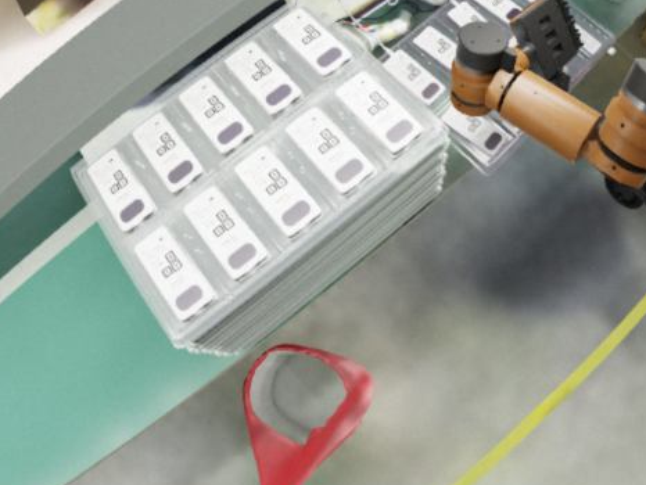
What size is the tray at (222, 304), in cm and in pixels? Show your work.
Actual size ≈ 50.6 cm
Opposite edges: (121, 263), (376, 58)
Size in pixels = √((376 - 121)² + (263 - 58)²) = 327 px
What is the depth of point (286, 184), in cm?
76.0
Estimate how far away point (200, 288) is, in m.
0.718
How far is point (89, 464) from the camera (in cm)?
91.0
